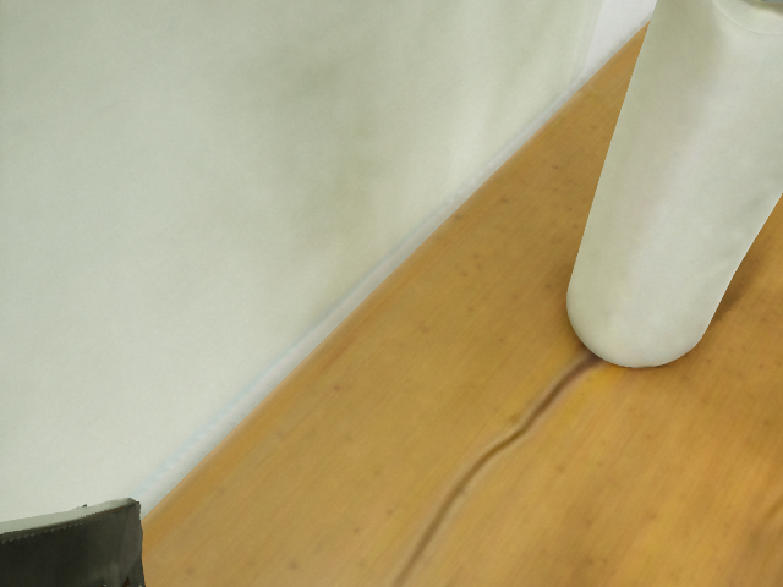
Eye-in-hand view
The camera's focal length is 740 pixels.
lateral correction for the surface at (672, 247) (mm)	113 right
lateral correction for the surface at (512, 250) (mm)	63 right
lateral correction for the surface at (633, 147) (mm)	91 right
